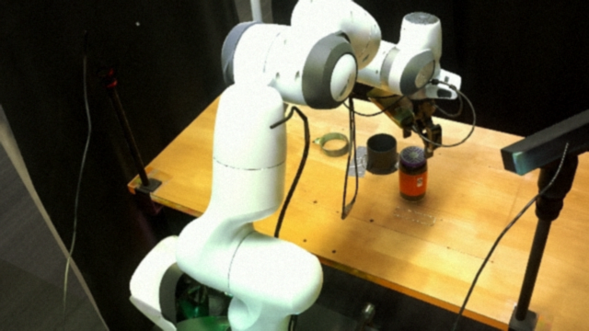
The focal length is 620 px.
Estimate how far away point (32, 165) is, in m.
1.39
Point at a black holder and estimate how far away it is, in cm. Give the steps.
Position in the image: (379, 149)
Edges: (381, 133), (381, 174)
Apparent span = 174 - 133 = 41 px
True span ~ 11.3 cm
Depth = focal length * true span / apparent span = 620 * 11.3 / 41 = 170.9 cm
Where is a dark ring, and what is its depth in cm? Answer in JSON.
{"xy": [335, 136], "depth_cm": 176.2}
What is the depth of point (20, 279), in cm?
266.5
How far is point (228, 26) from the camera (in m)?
2.08
